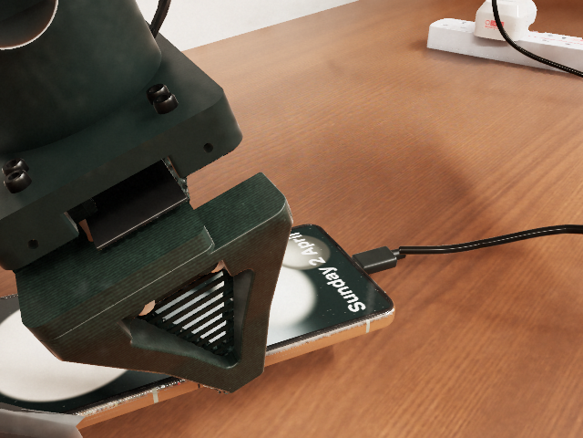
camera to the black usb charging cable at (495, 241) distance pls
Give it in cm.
Roughly 25.4 centimetres.
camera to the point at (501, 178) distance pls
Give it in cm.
Roughly 38.5 centimetres.
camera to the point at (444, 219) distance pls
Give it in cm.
Roughly 34.0 centimetres.
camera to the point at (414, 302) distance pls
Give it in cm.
Roughly 27.6 centimetres.
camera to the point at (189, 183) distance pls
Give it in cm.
Roughly 37.7 centimetres.
